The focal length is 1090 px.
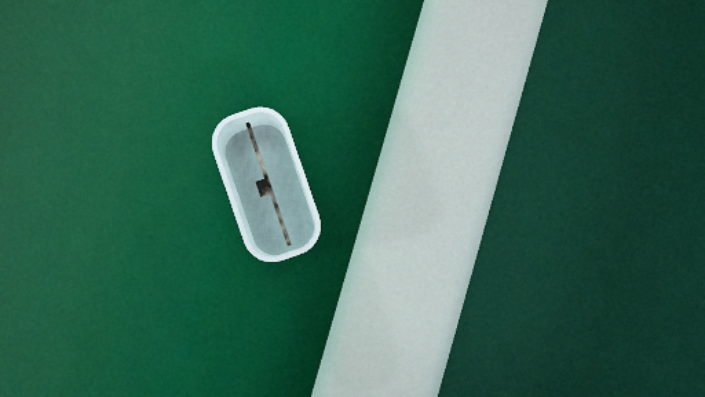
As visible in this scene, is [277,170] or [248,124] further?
[277,170]

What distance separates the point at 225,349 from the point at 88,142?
85 mm

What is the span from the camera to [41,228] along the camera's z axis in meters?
0.370

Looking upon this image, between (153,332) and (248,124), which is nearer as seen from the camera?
(248,124)

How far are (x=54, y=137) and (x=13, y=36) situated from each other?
0.037 metres

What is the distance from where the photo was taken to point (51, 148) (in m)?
0.371

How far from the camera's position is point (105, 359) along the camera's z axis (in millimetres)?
370

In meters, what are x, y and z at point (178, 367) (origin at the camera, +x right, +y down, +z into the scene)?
(-0.059, 0.058, 0.371)

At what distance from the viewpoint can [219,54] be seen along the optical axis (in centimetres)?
37.5

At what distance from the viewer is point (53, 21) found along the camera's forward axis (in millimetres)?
373

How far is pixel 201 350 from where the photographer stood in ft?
1.218

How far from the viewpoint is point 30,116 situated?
1.219 feet

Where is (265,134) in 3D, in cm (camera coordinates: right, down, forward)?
(-3.0, -2.2, 37.0)

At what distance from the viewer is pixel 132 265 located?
37.1 cm

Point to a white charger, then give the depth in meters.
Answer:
[248, 139], 0.370 meters

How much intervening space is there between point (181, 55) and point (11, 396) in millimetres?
129

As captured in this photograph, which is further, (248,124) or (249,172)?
(249,172)

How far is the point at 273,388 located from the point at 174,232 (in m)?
0.063
